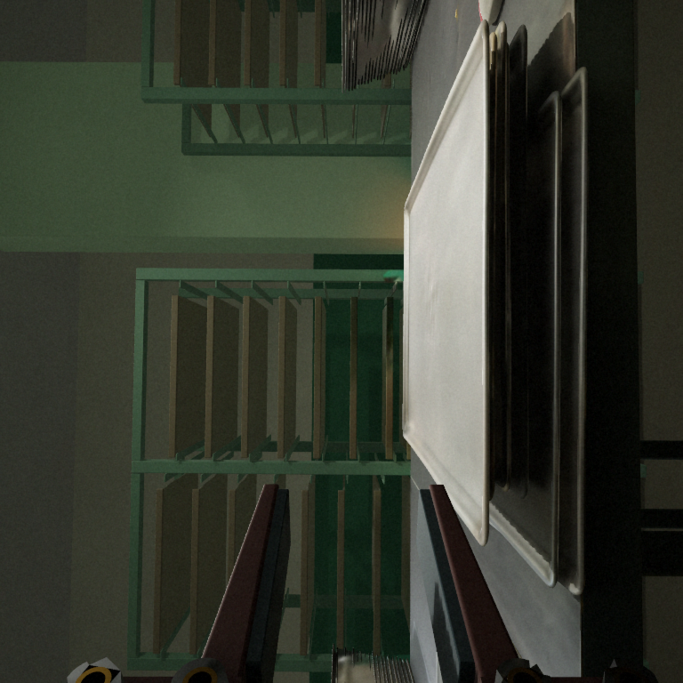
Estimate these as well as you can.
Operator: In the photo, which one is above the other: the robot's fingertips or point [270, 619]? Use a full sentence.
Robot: In the photo, the robot's fingertips are above point [270, 619].
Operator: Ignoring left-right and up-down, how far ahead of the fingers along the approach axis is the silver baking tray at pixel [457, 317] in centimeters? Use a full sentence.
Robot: Only counting the approach direction, the silver baking tray at pixel [457, 317] is forward of the fingertip plane by 28.8 centimeters.
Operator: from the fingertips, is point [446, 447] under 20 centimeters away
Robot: No.
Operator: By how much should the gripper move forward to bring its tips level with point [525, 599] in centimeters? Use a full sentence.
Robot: Ignoring sideways offset, point [525, 599] is ahead of the fingertips along the approach axis by 22.7 centimeters.
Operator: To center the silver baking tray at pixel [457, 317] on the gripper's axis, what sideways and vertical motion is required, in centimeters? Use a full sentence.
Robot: The alignment correction needed for the silver baking tray at pixel [457, 317] in the end effector's frame is 8.9 centimeters to the right and 2.4 centimeters down.
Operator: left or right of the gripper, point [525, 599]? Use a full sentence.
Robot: To bring the tool in line with point [525, 599], nudge it right.
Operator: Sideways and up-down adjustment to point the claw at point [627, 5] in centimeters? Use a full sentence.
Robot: The gripper is lined up with point [627, 5] once it moves 18.6 centimeters to the right and 19.3 centimeters up.
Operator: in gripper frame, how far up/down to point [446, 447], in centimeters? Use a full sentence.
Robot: In the gripper's frame, the vertical correction needed to align with point [446, 447] is 14.3 centimeters down.
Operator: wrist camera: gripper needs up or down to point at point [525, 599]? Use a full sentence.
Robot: Pointing the TCP at point [525, 599] means moving it in the image down.
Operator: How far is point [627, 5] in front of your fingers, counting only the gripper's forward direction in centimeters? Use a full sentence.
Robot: The remaining forward travel before the fingers are even with point [627, 5] is 28.3 centimeters.
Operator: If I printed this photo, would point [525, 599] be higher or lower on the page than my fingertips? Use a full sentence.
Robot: In the photo, point [525, 599] appears lower than the fingertips.
